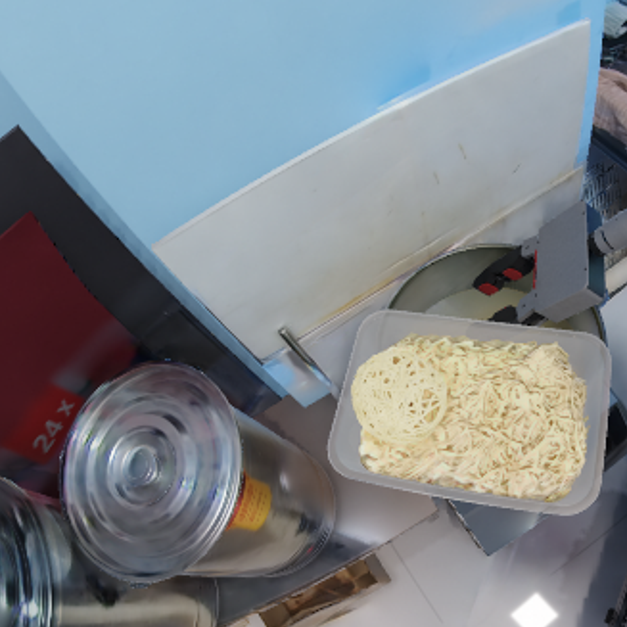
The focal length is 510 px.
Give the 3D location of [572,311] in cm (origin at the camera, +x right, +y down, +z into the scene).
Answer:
(38.8, 0.1, 69.3)

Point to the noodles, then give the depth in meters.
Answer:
[405,399], 0.678 meters

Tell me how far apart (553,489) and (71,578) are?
2.474 feet

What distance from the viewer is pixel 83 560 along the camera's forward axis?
740mm

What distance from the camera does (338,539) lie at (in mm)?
1109

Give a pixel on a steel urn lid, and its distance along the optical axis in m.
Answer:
[158, 522], 0.707 m

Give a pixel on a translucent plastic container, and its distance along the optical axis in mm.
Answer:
[593,353], 659 mm

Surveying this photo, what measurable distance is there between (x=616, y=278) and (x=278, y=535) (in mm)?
1246

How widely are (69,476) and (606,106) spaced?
1.354 meters

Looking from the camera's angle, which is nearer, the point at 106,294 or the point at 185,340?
the point at 106,294

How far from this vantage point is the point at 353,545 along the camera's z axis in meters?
1.092

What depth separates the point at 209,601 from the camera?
3.509 feet

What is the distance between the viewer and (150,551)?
2.236 feet

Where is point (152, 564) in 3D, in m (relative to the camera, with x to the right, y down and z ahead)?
(-0.244, 0.371, 0.665)

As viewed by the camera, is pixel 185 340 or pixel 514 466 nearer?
pixel 514 466

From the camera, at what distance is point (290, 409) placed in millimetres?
1306

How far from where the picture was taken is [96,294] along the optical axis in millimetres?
782

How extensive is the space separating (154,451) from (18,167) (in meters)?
0.486

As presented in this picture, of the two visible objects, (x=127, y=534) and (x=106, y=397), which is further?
(x=106, y=397)

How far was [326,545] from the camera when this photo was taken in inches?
43.70
